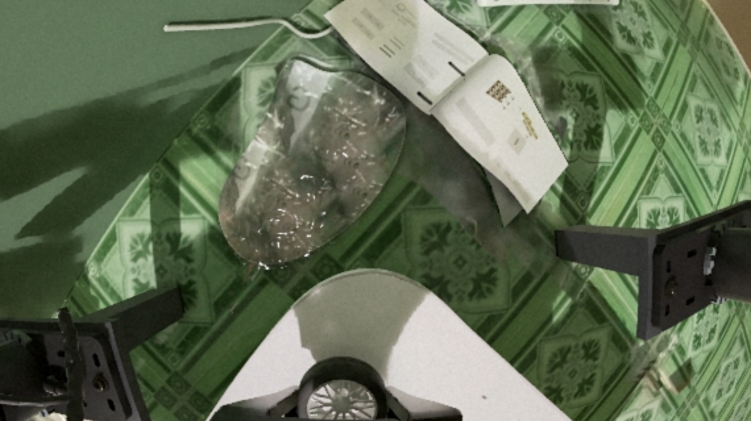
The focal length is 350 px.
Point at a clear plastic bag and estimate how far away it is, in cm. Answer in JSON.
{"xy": [278, 124], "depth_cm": 43.5}
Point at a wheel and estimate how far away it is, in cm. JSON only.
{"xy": [378, 407], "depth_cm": 16.3}
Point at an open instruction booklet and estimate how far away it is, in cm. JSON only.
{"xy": [386, 13], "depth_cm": 45.1}
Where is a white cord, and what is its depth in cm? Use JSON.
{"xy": [301, 33], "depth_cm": 44.9}
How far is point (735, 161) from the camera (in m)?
0.48
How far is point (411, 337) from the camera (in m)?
0.21
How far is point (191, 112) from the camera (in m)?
0.45
